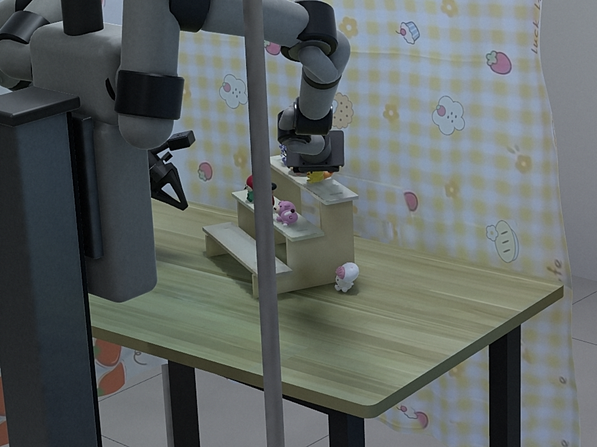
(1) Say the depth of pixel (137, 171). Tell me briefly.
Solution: Looks like 2.48 m.
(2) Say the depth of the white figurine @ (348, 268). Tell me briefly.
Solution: Looks like 2.91 m.
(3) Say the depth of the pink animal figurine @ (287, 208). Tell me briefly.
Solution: Looks like 2.96 m.
